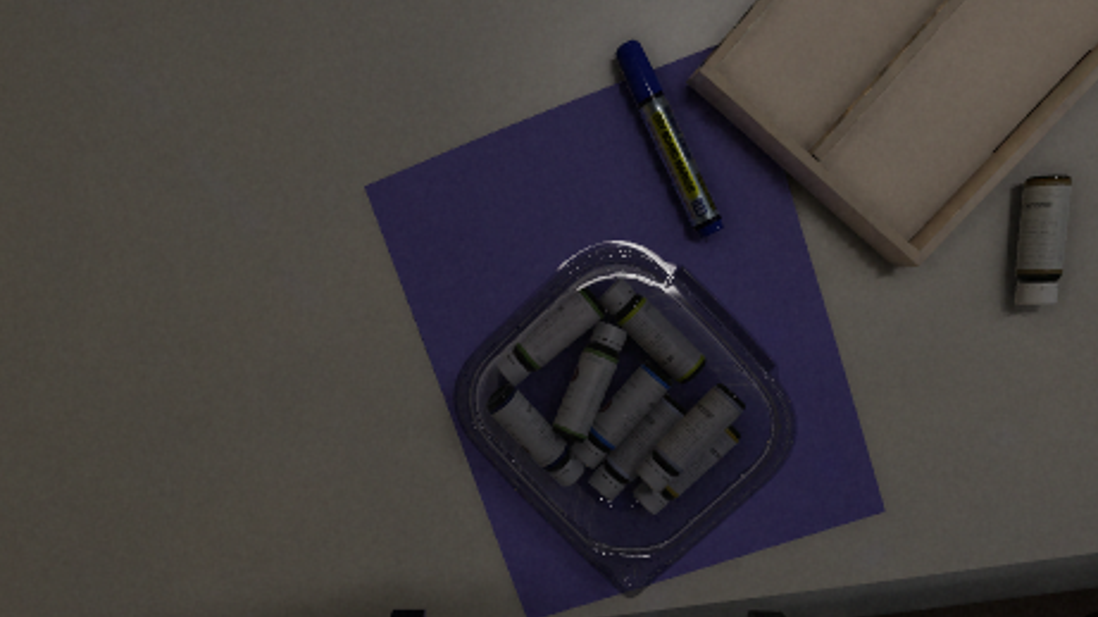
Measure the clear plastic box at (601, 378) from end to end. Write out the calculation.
Actual size ≈ 18.0 cm
Edge pixels: (526, 300), (732, 514)
Apparent size = √((732 - 526)² + (514 - 300)²) = 297 px
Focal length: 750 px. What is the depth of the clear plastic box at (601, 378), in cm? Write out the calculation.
Distance = focal length · actual size / apparent size = 750 · 18.0 / 297 = 45.5 cm
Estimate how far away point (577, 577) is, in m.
0.532
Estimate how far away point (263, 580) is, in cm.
54.9
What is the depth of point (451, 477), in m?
0.528
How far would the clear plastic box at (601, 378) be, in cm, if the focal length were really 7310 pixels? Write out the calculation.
Distance = focal length · actual size / apparent size = 7310 · 18.0 / 297 = 443.0 cm
